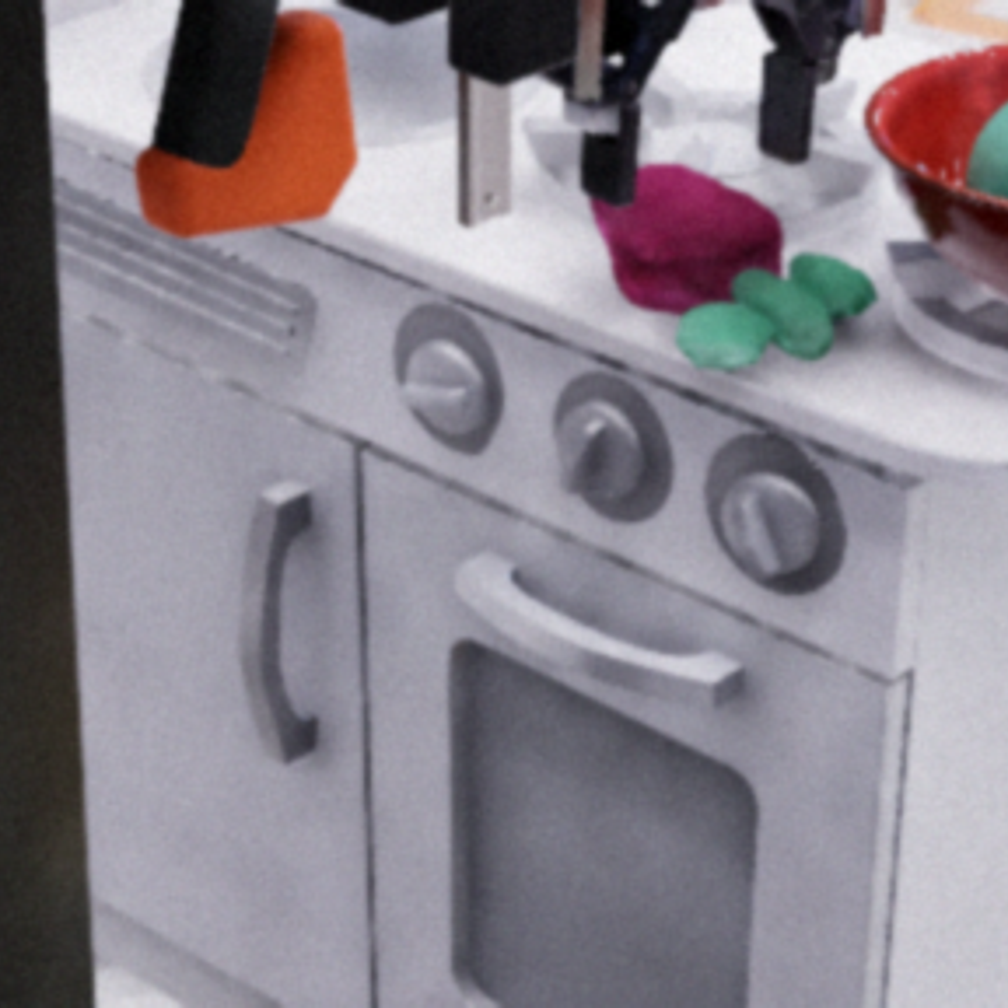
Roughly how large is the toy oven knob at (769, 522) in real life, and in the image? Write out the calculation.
True span ~ 3.6 cm
Opposite edges: (740, 479), (799, 566)
Span in the image = sqrt((799 - 740)**2 + (566 - 479)**2) = 105 px
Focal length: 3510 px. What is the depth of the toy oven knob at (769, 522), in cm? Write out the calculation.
Distance = focal length * true span / span in the image = 3510 * 3.6 / 105 = 120.3 cm
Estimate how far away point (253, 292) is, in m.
1.35
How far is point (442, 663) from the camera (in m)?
1.36
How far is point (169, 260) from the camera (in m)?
1.39
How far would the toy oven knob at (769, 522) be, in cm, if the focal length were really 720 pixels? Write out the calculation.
Distance = focal length * true span / span in the image = 720 * 3.6 / 105 = 24.7 cm
